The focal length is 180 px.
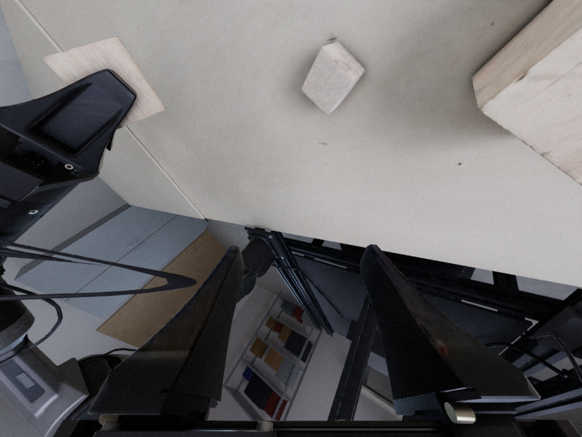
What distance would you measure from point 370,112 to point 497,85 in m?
0.111

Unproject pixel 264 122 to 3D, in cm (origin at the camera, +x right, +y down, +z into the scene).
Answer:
(-4.2, -15.1, 28.2)

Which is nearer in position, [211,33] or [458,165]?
[458,165]

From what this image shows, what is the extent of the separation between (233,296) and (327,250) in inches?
16.76

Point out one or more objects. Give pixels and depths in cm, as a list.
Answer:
- wooden cube (147, 98): 15.4 cm

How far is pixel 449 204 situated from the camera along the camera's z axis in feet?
0.729

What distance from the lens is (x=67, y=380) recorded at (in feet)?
0.767

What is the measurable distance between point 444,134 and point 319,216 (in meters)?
0.225

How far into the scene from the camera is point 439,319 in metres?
0.071

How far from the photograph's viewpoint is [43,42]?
0.455 metres

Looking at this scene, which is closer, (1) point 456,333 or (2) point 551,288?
(1) point 456,333

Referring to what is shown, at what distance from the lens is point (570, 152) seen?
97 mm

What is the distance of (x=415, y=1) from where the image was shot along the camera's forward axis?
0.449 feet

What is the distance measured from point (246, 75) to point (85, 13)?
14.35 inches

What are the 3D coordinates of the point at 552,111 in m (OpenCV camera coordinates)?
(0.133, -0.055, 0.091)

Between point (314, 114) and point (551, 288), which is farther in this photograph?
point (551, 288)

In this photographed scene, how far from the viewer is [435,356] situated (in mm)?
61

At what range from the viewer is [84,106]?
133 mm
